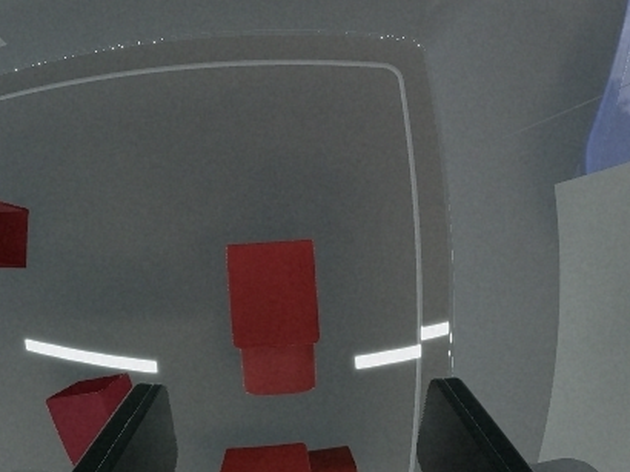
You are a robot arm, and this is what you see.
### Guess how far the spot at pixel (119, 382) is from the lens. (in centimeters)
13.4

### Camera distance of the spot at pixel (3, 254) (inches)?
5.5

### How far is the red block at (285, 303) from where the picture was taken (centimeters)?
12.6

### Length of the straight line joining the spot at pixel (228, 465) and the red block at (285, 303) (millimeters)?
80

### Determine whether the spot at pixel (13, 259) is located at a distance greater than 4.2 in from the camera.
yes

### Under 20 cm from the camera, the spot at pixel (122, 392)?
yes

